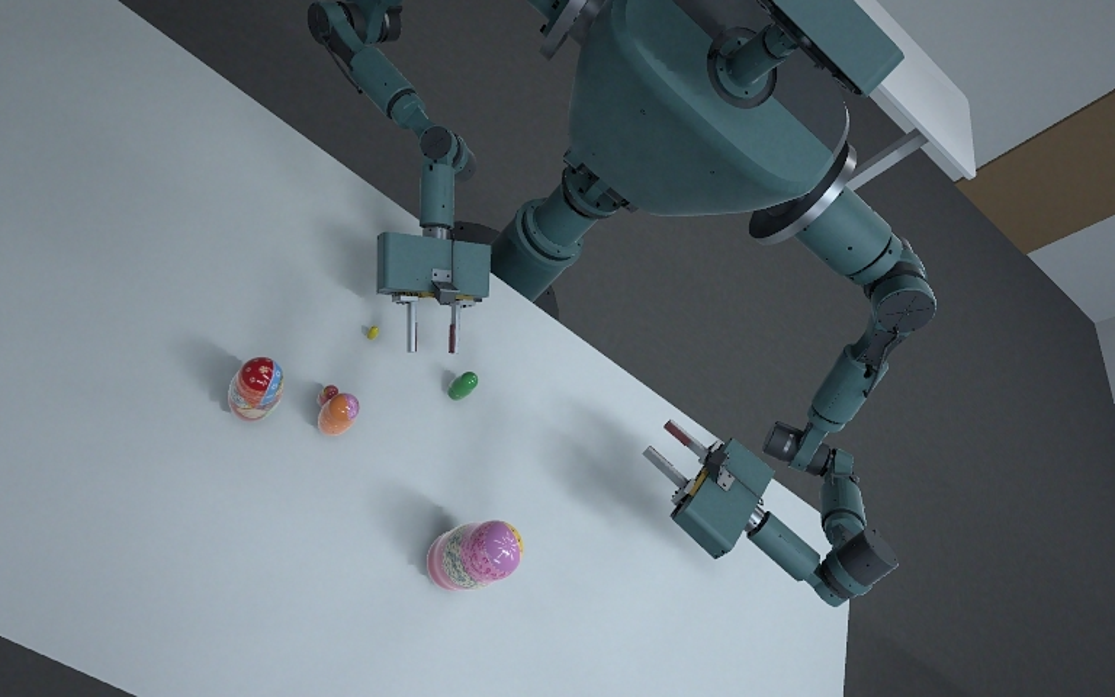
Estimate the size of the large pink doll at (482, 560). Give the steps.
Physical size ≈ 8.1 cm
Endpoints: (482, 521), (482, 588)
Apparent size = 588 - 521 = 67 px
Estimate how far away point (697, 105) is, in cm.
66.7
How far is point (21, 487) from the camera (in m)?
0.603
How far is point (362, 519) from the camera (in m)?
0.758
